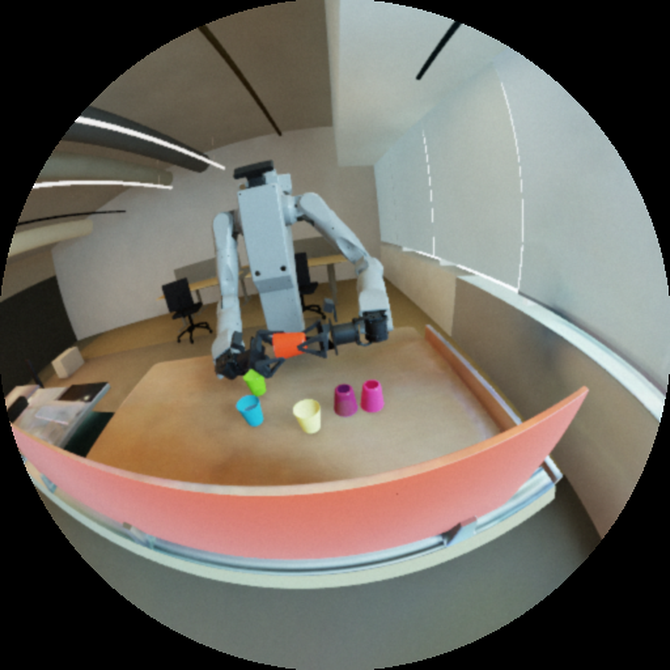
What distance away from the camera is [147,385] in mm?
924

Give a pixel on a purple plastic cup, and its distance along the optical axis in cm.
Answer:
[342,401], 66.6 cm

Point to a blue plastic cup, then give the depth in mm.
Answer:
(249,412), 634 mm

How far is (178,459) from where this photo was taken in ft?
1.778

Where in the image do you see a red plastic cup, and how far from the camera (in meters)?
(288, 339), 0.601 meters

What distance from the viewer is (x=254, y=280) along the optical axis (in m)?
0.986

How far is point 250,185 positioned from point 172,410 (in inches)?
39.33

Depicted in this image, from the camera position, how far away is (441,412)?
0.637 meters

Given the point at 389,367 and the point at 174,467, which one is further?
the point at 389,367

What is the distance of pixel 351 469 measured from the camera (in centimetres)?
51.7

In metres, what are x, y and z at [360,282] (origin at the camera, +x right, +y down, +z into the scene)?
(0.091, -0.189, 0.811)

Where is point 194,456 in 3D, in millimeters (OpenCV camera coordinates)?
(-438, 377, 562)

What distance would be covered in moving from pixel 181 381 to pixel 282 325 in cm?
59.2

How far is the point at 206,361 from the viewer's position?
1.090 meters

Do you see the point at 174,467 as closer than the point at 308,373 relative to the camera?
Yes

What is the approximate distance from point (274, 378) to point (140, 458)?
0.628 m

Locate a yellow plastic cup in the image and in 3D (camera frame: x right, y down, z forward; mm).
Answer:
(312, 408), at (-68, 221, 667)

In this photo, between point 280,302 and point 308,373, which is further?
point 280,302

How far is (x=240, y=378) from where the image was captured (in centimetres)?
92.8

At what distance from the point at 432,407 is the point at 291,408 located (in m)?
0.462

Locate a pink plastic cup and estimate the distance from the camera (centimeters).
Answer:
(370, 391), 66.3 centimeters

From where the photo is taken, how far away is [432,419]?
2.041 ft
